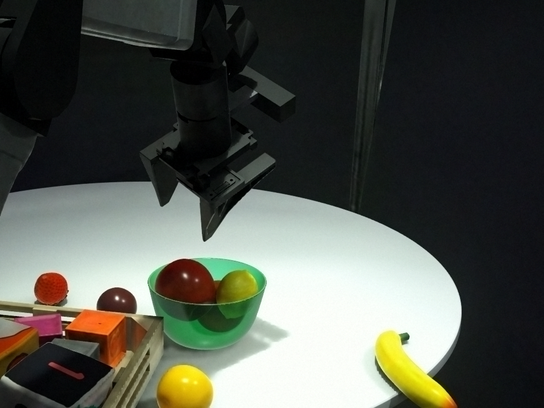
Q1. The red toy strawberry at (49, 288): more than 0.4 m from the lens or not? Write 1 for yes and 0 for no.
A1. 1

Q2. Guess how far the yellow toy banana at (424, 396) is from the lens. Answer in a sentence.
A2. The yellow toy banana at (424, 396) is at a depth of 0.81 m.

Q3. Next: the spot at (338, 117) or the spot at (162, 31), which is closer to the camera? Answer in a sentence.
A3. Looking at the spot at (338, 117) and the spot at (162, 31), the camera sits closer to the spot at (162, 31).

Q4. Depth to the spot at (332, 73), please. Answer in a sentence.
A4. Looking through the camera, the spot at (332, 73) is about 1.70 m away.

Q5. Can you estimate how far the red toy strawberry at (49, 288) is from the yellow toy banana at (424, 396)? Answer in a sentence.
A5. A straight line from the yellow toy banana at (424, 396) to the red toy strawberry at (49, 288) would be 0.53 m long.

